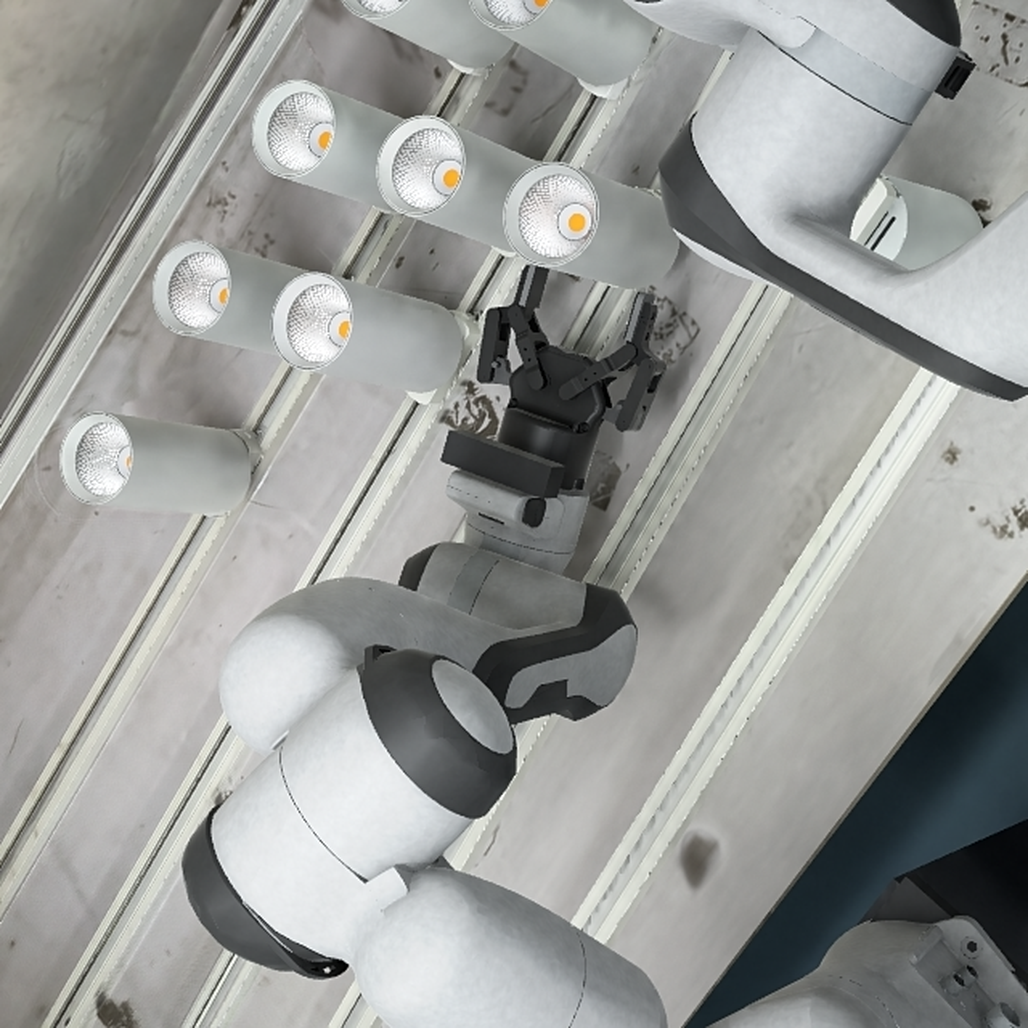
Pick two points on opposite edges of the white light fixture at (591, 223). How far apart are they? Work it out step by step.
True size ≈ 7.3 cm
Opposite edges: (577, 275), (605, 178)
Size in pixels = √((605 − 577)² + (275 − 178)²) = 101 px
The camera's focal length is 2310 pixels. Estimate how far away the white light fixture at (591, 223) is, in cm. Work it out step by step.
Distance from the camera = focal length × true size ÷ size in pixels = 2310 × 7.3 ÷ 101 = 167.0 cm
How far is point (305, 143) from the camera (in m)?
1.813
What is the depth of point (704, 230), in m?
1.158
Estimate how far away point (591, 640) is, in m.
1.636
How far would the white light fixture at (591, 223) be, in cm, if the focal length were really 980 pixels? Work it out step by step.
Distance from the camera = focal length × true size ÷ size in pixels = 980 × 7.3 ÷ 101 = 70.8 cm
